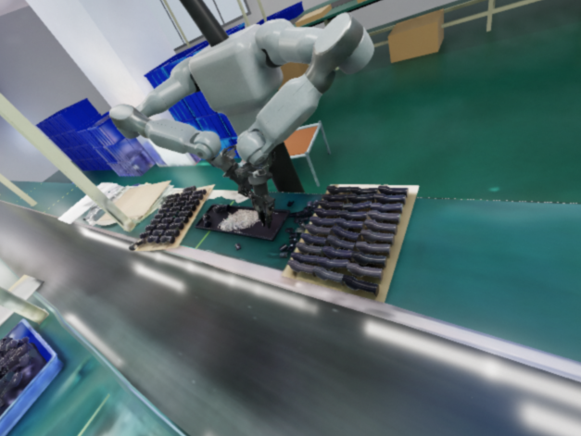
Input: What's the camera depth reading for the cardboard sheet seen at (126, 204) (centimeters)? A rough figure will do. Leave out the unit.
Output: 170
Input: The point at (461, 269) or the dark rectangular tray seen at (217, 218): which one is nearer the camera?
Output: point at (461, 269)
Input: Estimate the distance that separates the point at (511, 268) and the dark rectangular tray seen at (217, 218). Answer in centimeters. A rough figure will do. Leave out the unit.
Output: 103
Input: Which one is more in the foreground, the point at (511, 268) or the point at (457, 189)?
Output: point at (511, 268)
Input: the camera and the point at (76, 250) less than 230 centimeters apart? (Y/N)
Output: Y
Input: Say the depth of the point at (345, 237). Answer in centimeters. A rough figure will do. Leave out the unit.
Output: 86
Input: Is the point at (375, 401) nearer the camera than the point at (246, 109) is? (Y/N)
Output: Y
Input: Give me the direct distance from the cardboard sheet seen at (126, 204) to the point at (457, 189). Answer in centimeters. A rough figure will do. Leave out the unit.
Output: 218
